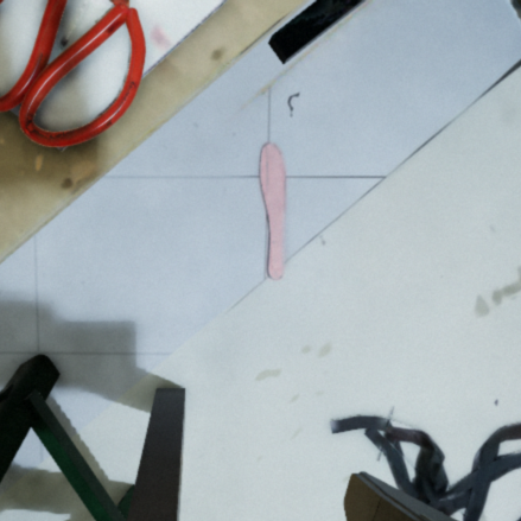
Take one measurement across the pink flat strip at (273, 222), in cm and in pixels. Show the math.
Actual size ≈ 21.0 cm
Opposite edges: (268, 144), (276, 268)
Size in the image = √((276 − 268)² + (268 − 144)²) = 124 px
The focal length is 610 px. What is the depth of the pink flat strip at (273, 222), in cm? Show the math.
Depth = focal length × actual size ÷ size in the image = 610 × 21.0 ÷ 124 = 103.3 cm
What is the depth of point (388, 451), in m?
1.092
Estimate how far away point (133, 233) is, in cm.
105.5
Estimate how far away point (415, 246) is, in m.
1.050
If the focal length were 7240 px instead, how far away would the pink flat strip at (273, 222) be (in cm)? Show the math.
Depth = focal length × actual size ÷ size in the image = 7240 × 21.0 ÷ 124 = 1226.1 cm
